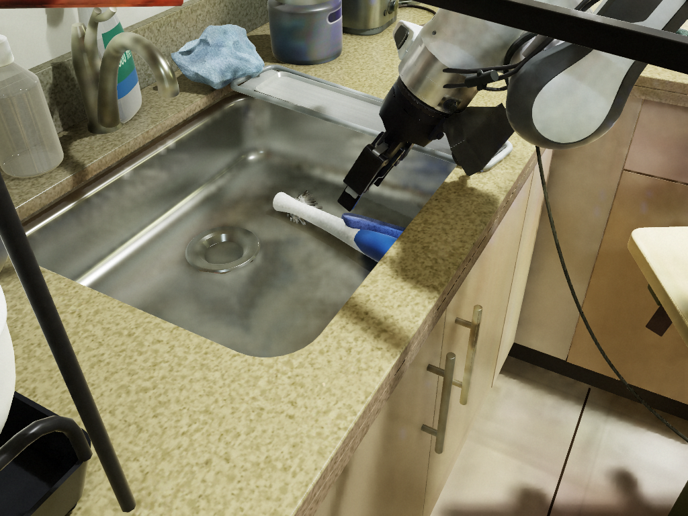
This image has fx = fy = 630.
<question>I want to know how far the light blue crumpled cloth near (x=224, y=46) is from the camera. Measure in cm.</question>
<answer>Depth: 103.7 cm.</answer>
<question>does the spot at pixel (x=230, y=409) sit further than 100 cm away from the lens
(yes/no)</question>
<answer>no</answer>
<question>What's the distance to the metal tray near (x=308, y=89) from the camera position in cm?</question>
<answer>It's about 103.6 cm away.</answer>
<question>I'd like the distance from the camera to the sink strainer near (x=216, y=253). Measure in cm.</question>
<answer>It's 97.6 cm away.</answer>
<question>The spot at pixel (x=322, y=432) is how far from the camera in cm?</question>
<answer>Approximately 51.8 cm.</answer>
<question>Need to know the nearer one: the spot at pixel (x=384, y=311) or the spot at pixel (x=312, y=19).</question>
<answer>The spot at pixel (x=384, y=311), I think.</answer>
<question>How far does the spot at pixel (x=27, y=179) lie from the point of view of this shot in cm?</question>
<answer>About 83.6 cm.</answer>
